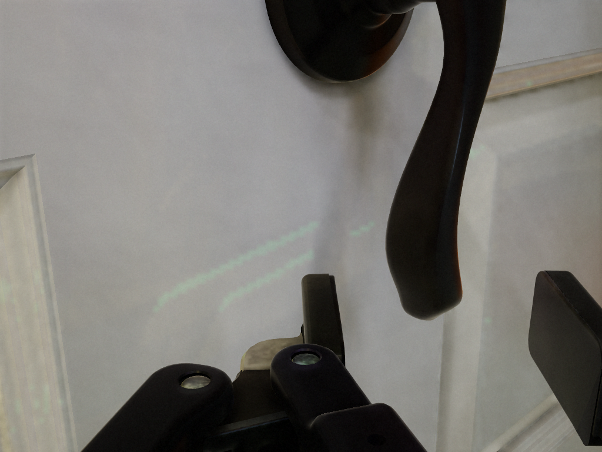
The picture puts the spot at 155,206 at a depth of 20 cm.
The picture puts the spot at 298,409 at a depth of 11 cm.
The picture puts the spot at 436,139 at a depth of 20 cm.
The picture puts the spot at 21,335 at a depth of 19 cm.
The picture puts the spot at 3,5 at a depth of 16 cm.
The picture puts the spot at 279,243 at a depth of 24 cm.
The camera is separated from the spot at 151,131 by 19 cm.
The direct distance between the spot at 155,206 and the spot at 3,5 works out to 6 cm.
